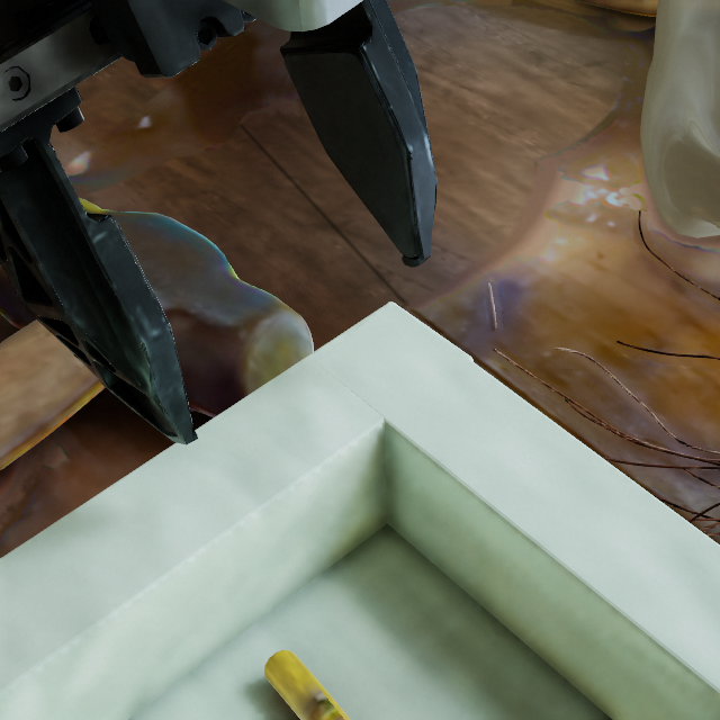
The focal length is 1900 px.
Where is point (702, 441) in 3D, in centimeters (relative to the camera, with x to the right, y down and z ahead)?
(9.4, 2.2, 52.1)

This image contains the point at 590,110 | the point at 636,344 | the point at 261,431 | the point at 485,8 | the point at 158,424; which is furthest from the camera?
the point at 485,8

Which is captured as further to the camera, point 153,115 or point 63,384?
point 153,115

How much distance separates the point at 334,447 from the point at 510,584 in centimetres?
4.8

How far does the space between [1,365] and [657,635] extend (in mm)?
217

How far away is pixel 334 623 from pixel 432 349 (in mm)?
68

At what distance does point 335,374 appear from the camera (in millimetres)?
426

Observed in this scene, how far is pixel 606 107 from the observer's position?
2.192 ft

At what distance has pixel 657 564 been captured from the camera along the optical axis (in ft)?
1.226

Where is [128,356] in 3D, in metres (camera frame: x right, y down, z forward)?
(-0.044, -0.001, 0.358)

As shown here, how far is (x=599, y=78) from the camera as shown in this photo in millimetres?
685

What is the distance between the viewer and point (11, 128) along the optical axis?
0.333 m

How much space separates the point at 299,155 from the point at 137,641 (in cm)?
30.0

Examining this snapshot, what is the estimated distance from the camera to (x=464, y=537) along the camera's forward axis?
15.86 inches

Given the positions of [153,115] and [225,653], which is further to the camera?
[153,115]

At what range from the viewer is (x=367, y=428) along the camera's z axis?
410 millimetres

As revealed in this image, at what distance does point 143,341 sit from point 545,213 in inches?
11.15

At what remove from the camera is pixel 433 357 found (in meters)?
0.430

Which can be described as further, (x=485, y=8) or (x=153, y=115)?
(x=485, y=8)

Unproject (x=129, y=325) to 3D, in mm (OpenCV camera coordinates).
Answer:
(-43, -6, 353)

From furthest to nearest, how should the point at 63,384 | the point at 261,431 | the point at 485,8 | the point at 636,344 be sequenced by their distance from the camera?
1. the point at 485,8
2. the point at 636,344
3. the point at 63,384
4. the point at 261,431

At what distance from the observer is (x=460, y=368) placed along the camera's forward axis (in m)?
0.426

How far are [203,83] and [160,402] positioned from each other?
0.345 meters
